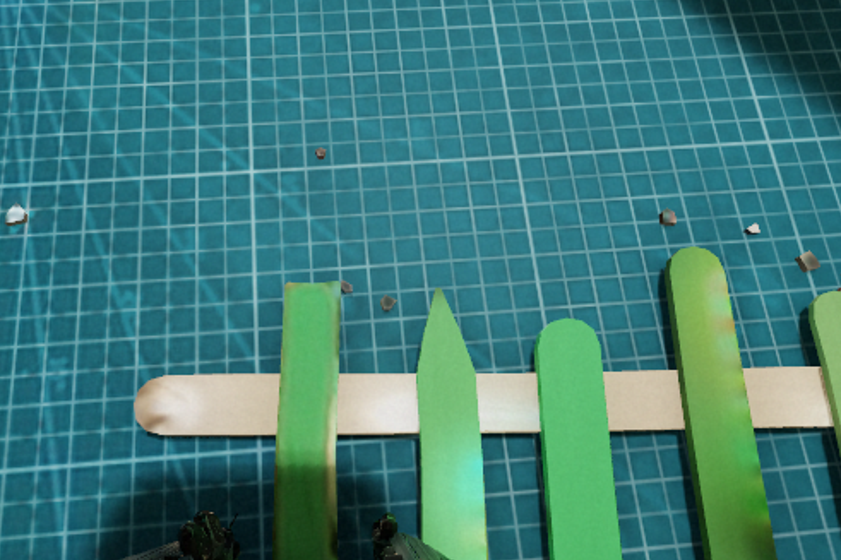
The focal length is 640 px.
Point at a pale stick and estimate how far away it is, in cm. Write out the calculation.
Location: (156, 410)
Opposite edges: (133, 405), (277, 405)
Size in pixels = 277 - 133 = 144 px
Actual size ≈ 2.3 cm
Distance = focal length * actual size / size in pixels = 640 * 2.3 / 144 = 10.2 cm
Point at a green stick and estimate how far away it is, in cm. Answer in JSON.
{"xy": [307, 410], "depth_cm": 10.2}
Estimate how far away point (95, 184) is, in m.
0.117
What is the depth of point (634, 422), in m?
0.105
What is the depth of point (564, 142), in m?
0.123
